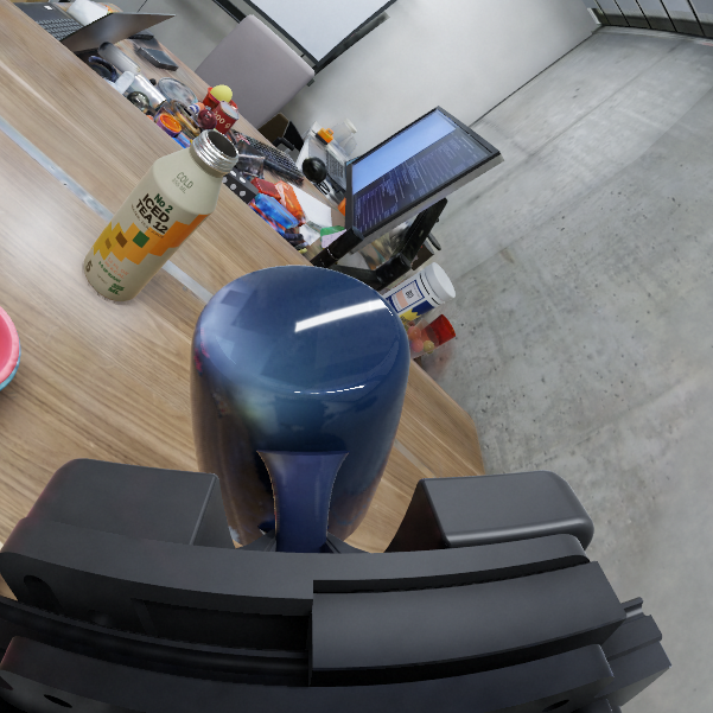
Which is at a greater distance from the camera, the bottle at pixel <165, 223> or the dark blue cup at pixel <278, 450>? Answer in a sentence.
Seen from the camera, of the bottle at pixel <165, 223> and the dark blue cup at pixel <278, 450> the further one is the bottle.
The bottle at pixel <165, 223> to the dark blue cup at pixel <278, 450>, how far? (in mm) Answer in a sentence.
Between the bottle at pixel <165, 223> and the dark blue cup at pixel <278, 450>, the distance is 261 mm.
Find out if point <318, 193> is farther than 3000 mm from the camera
no
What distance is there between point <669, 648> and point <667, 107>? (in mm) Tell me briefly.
Straight-line distance, point <669, 648> to point <667, 107>: 1547 mm.
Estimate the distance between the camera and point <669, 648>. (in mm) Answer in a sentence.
Point <669, 648> sits 465 mm from the camera.
